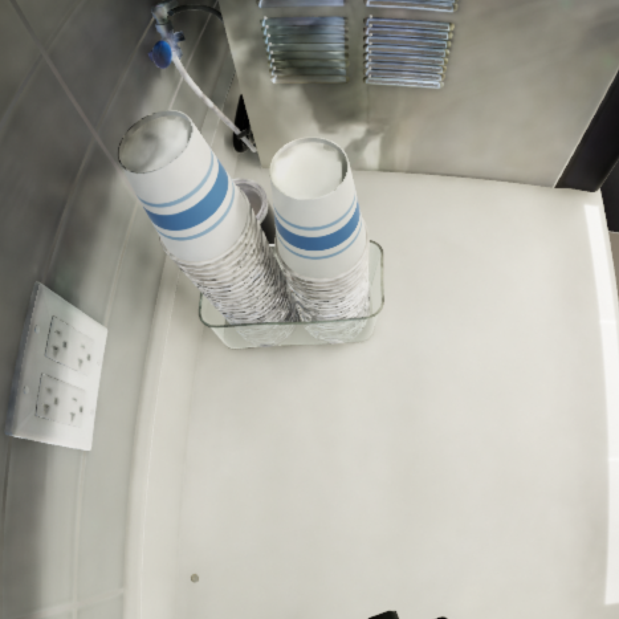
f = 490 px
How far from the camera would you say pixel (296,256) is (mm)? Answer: 421 millimeters
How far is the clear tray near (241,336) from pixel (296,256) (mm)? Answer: 191 millimeters
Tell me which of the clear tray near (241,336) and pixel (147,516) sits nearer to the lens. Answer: pixel (147,516)
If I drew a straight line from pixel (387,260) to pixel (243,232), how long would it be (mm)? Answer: 298 millimeters
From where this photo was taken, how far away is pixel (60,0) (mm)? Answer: 305 millimeters
